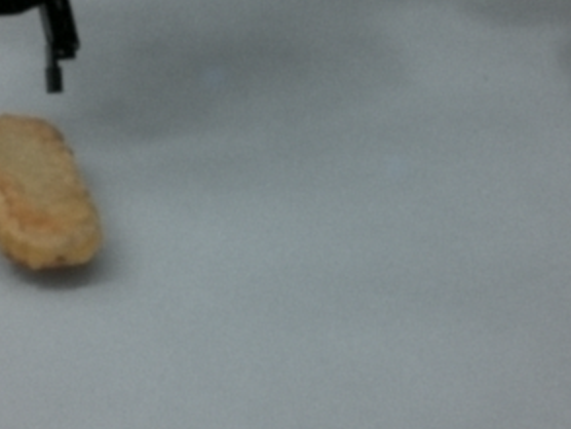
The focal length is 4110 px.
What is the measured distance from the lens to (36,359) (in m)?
2.438

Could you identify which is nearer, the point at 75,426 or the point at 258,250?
the point at 75,426

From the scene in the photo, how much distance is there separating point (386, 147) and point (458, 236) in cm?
10.9

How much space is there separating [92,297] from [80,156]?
159 millimetres

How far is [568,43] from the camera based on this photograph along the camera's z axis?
9.231ft

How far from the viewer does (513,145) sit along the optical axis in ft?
8.845

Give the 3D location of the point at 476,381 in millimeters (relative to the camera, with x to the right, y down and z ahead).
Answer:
(114, 100, 2466)

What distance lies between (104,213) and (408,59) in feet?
0.973

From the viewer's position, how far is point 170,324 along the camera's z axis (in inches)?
97.75

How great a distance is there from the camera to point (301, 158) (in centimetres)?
265.5

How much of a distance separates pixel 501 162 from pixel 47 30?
31.0 cm

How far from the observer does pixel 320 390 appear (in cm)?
244.1

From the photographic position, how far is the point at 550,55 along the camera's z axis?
9.180 ft

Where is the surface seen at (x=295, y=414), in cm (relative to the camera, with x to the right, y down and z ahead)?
(0.6, 11.7, 241.8)

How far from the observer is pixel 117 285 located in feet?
8.242
